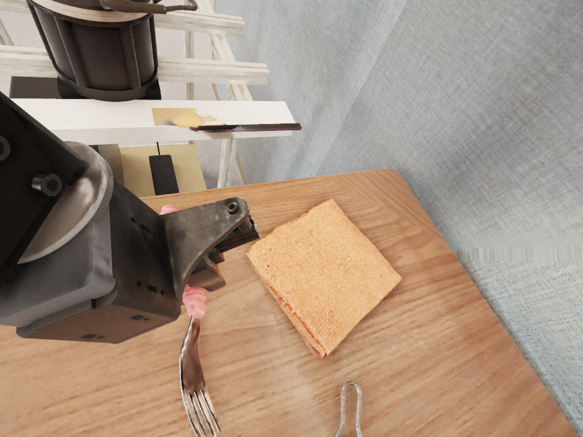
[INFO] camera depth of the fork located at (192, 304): 152 mm
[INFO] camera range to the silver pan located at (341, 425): 167 mm
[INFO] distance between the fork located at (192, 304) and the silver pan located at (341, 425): 115 mm
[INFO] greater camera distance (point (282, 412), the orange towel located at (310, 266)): the orange towel located at (310, 266)
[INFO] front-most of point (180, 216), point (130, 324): point (130, 324)
